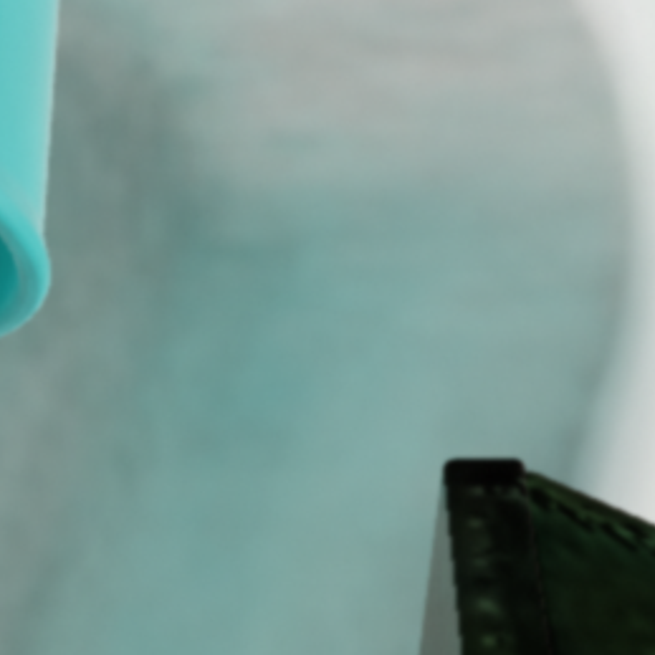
Which is the far one, pixel (82,94) or pixel (636,203)?
1. pixel (636,203)
2. pixel (82,94)
Answer:
2
Which is the far one, pixel (572,469) or pixel (92,550)?
1. pixel (92,550)
2. pixel (572,469)
Answer:
1
Tell me how far it is between pixel (173,289) and pixel (636,203).
1. 53 millimetres
2. 38 millimetres
3. 75 millimetres
Answer:
1
Judge whether pixel (203,529) lies more than 91 millimetres away from the camera.
1. Yes
2. No
Answer:
1
What depth does the camera see pixel (183,307) at?
1. 186 millimetres
2. 62 millimetres
3. 108 millimetres
Answer:
1
